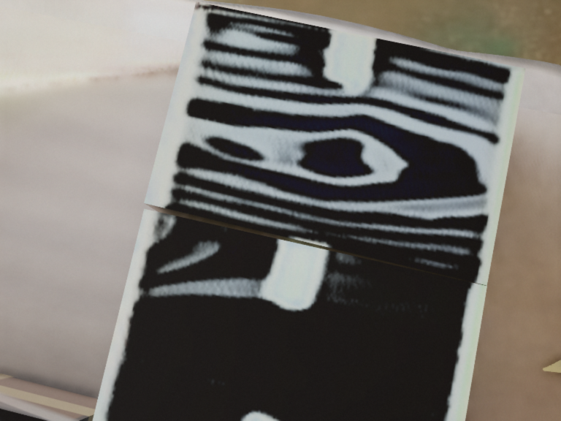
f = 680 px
[request] How distant is the spot at pixel (280, 72) from the spot at pixel (463, 327) (m)? No need to be exact.
[reply] 0.19 meters
[request] Looking at this photo, what's the depth of the spot at pixel (483, 243) (m)? No need to be exact.
[reply] 0.40 meters
[request] What depth would a depth sensor at the camera report for the spot at pixel (160, 202) (m)? No need to be exact.
[reply] 0.41 meters
